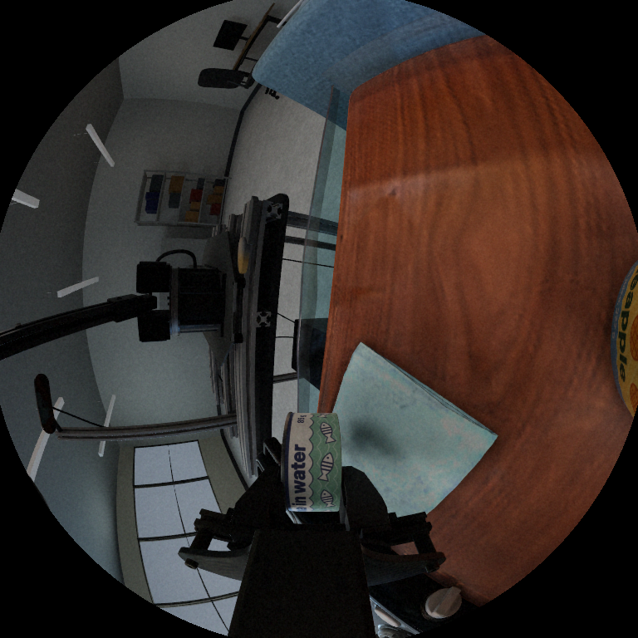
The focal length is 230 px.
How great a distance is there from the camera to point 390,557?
0.042 m

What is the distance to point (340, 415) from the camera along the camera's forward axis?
16.5 cm

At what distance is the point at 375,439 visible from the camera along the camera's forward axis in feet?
0.442

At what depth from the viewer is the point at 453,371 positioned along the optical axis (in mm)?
97

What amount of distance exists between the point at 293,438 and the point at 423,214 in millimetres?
137

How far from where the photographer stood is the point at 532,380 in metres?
0.064

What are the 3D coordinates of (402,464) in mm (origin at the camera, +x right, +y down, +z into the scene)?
(52, 91, 115)

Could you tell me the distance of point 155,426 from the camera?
31.7 cm

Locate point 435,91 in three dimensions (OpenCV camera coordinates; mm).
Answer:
(73, -143, 77)

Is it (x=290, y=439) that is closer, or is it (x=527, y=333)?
(x=527, y=333)

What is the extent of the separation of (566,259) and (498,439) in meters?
0.086

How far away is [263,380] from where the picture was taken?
329 millimetres

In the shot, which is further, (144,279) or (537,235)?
(144,279)

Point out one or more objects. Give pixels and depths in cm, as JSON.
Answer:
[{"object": "small can", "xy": [306, 448], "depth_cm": 10.0}]

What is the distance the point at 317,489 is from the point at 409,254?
0.132m

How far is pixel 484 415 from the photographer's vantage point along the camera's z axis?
8.2 cm

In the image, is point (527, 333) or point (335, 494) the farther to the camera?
point (335, 494)

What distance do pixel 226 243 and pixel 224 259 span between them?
22 mm
